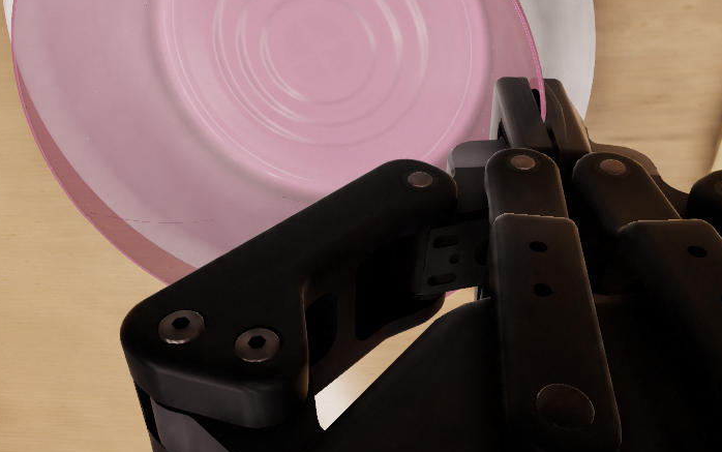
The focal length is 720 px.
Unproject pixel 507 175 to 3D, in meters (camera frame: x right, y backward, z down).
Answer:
(0.024, -0.118, -0.008)

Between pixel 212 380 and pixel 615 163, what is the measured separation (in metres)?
0.08

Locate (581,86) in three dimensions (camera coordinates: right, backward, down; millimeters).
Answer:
(54, -175, -34)

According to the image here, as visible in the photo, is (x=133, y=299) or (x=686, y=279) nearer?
(x=686, y=279)

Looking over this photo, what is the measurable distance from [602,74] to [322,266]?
0.13 meters

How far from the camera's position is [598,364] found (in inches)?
3.08

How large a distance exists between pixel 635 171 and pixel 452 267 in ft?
0.11

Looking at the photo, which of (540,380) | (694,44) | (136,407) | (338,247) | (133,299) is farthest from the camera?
(136,407)

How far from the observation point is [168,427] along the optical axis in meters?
0.09

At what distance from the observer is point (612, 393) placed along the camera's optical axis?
0.249 feet

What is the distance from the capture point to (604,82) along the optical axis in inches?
7.67

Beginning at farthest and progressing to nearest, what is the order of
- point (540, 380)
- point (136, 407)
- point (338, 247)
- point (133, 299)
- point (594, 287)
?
1. point (136, 407)
2. point (133, 299)
3. point (594, 287)
4. point (338, 247)
5. point (540, 380)

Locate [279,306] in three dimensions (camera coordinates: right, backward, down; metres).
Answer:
(-0.010, -0.091, 0.010)

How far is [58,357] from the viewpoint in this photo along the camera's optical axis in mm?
305

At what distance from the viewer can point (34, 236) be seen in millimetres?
268

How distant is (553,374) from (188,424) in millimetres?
44

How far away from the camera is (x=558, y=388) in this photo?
0.246ft

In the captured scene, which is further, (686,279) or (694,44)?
(694,44)

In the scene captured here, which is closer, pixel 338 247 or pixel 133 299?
pixel 338 247

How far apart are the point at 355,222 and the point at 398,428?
36mm

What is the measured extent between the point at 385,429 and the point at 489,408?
12 millimetres

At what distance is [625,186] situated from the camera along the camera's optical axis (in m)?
0.12

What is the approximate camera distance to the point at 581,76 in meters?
0.17
